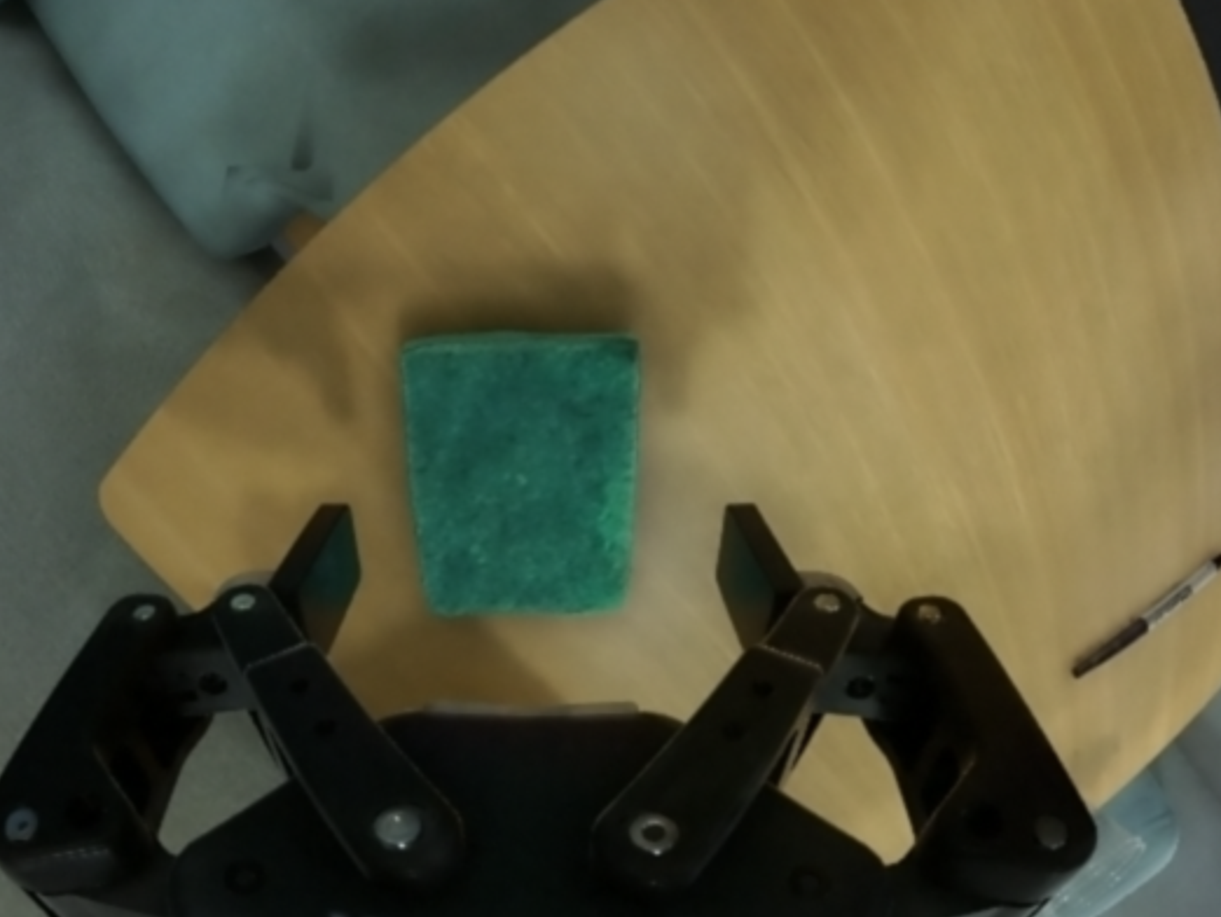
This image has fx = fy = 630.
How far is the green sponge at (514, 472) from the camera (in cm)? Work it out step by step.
Actual span ~ 6.1 cm
Endpoints: (407, 472), (636, 472)
Span in pixels = 636 - 407 = 229 px
Depth = focal length * actual span / span in pixels = 630 * 6.1 / 229 = 16.8 cm
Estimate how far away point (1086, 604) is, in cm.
21.4
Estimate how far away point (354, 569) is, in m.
0.139
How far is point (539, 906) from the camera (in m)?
0.050
